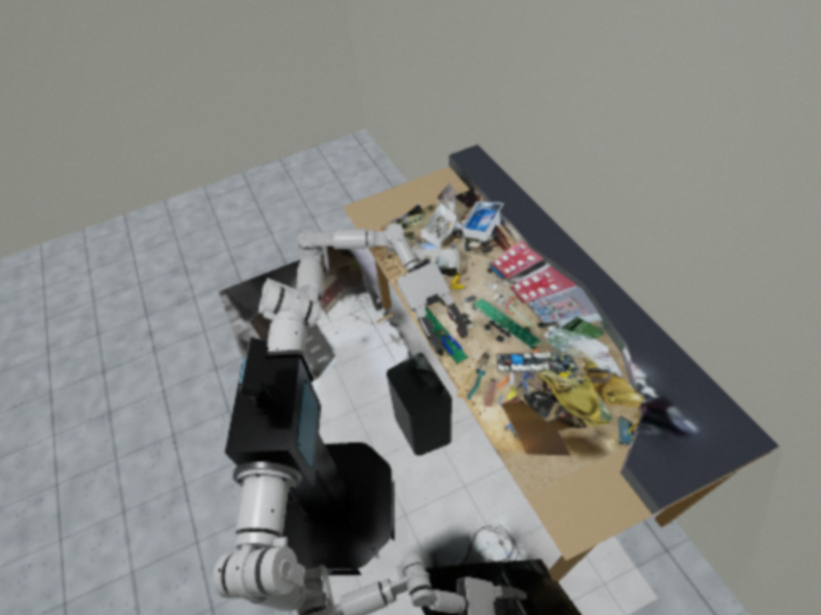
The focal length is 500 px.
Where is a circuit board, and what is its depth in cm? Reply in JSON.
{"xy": [566, 301], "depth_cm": 179.0}
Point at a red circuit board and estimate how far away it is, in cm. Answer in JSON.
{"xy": [529, 293], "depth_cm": 181.7}
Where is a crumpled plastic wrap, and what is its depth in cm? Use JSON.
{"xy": [588, 349], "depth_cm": 163.4}
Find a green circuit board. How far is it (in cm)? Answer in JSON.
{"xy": [479, 305], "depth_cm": 184.1}
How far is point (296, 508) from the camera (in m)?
2.016
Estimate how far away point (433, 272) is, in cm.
175.9
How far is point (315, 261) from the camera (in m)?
1.793
